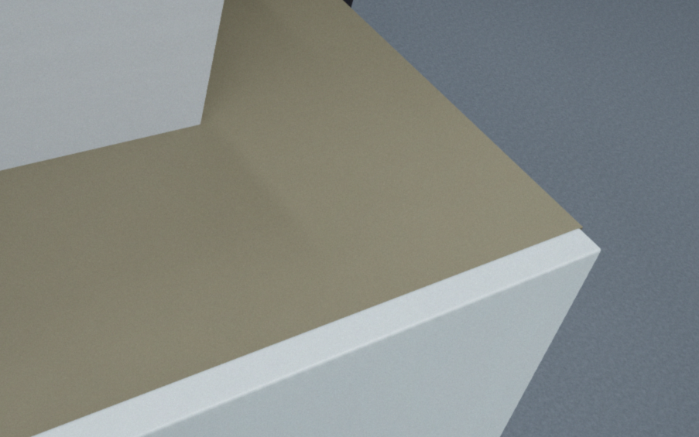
| the point at (512, 417) range from camera (cm) | 92.4 |
| dist the point at (665, 403) to the point at (396, 359) (cm) | 70.0 |
| distance from the point at (512, 417) to the point at (460, 367) (cm) | 56.7 |
| depth of the point at (665, 403) (cm) | 98.0 |
| measured distance the point at (594, 402) to the point at (431, 316) (cm) | 66.1 |
| the point at (396, 359) distance from lens (cm) | 34.2 |
